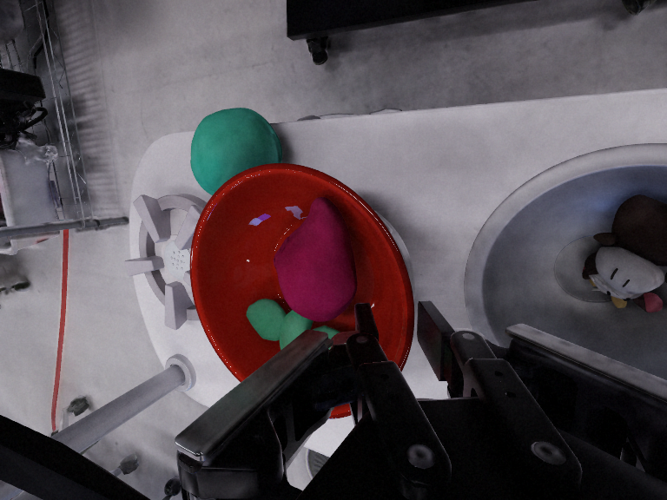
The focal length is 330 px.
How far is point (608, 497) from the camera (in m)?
0.064
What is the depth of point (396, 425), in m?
0.076
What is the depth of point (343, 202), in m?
0.203
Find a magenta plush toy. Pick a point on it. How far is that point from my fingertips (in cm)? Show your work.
Where the fingertips would meet: at (392, 319), depth ≈ 17.0 cm
Magenta plush toy: at (318, 240), depth ≈ 19.6 cm
Forward = object depth - fingertip depth = 19.6 - 17.0 = 2.6 cm
Right of the fingertips ≈ -3.9 cm
Down from the fingertips ≈ -4.1 cm
Total distance = √(forward² + right² + down²) = √(2.6² + (-3.9)² + (-4.1)²) = 6.2 cm
